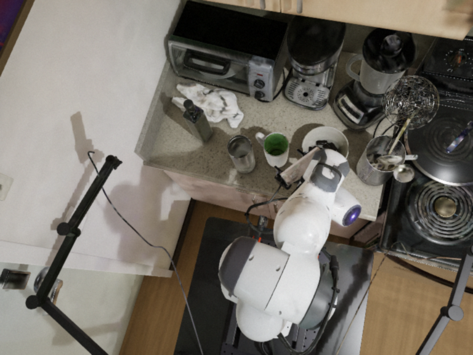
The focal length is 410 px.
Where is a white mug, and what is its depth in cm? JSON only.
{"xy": [274, 140], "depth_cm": 140.3}
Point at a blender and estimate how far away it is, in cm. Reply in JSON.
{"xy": [385, 56], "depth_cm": 116.1}
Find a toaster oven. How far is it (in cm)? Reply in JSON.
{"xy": [199, 34], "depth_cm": 140.5}
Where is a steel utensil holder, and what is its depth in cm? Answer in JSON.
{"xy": [375, 143], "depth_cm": 133.1}
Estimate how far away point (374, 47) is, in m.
1.167
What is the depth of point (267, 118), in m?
1.517
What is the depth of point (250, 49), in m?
1.365
